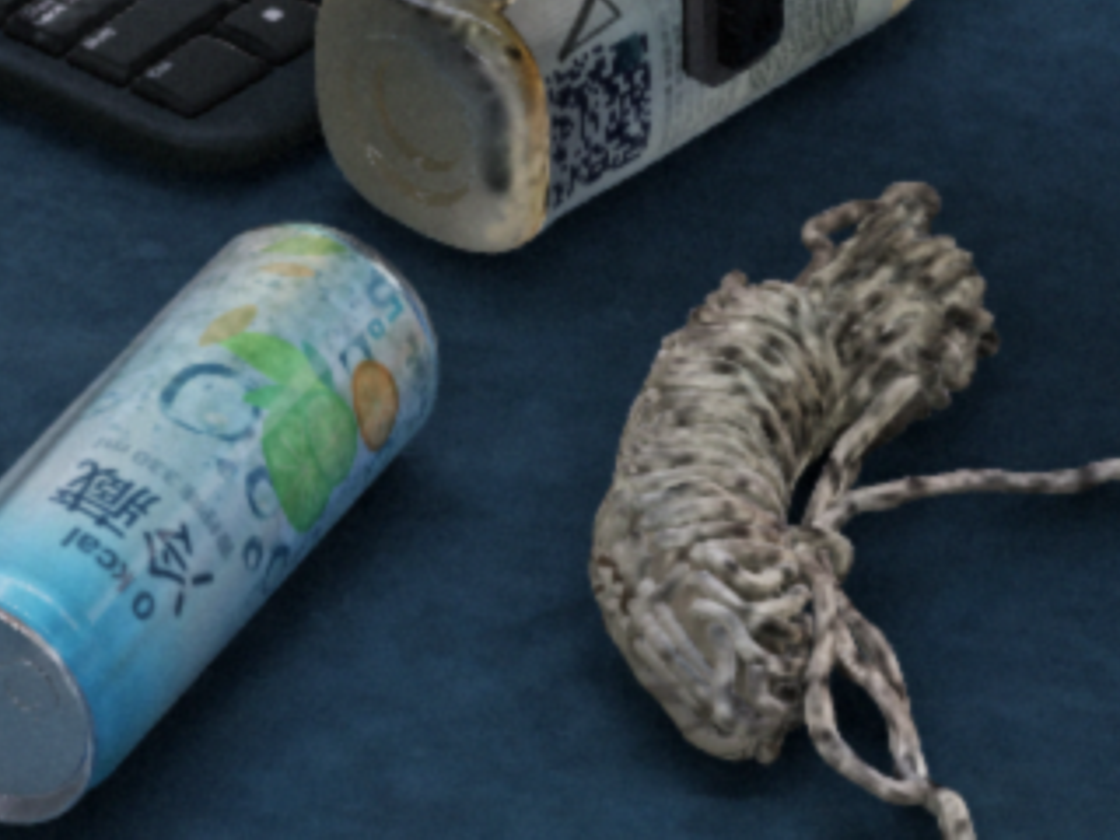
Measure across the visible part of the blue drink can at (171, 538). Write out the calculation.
Actual size ≈ 5.6 cm
Edges: (53, 424), (251, 615)
Apparent size = sqrt((251 - 53)^2 + (615 - 424)^2) = 275 px
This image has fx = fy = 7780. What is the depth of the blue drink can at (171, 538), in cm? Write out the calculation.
Distance from the camera = focal length * actual size / apparent size = 7780 * 5.6 / 275 = 158.4 cm
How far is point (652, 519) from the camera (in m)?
1.567
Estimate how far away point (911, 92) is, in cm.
176.7
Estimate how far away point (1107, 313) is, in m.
1.691
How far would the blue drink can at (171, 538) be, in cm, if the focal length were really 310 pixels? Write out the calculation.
Distance from the camera = focal length * actual size / apparent size = 310 * 5.6 / 275 = 6.3 cm
